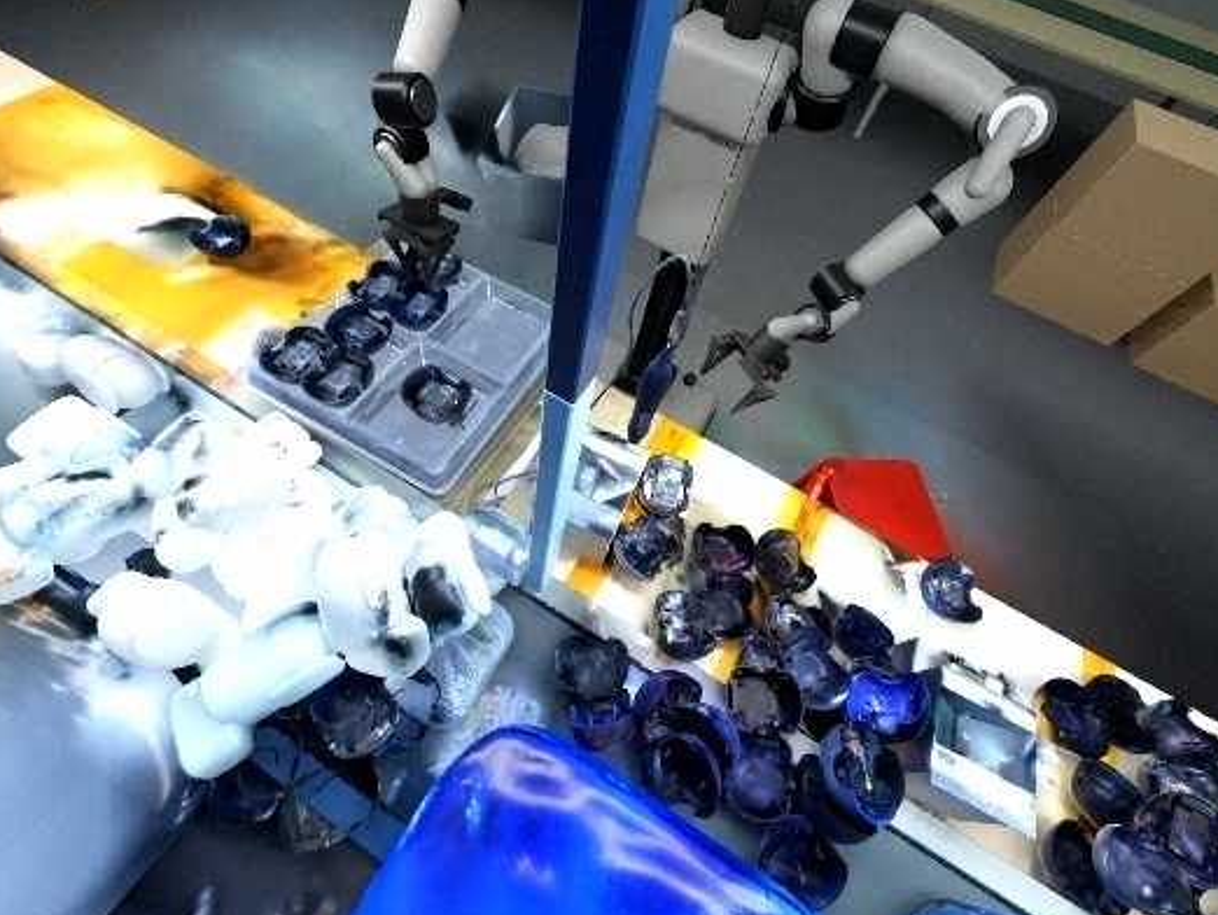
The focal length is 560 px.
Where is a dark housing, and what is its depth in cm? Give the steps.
Position in the image: (687, 636)
Opposite edges: (667, 590), (691, 662)
Apparent size = sqrt((691 - 667)**2 + (662 - 590)**2) = 76 px
Real size ~ 10.6 cm
Distance from the camera = focal length * real size / apparent size = 560 * 10.6 / 76 = 78.1 cm
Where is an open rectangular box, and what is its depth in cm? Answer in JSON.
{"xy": [981, 727], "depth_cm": 73.3}
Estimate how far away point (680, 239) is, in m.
1.115
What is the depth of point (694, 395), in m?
1.804
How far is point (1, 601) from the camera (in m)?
0.627
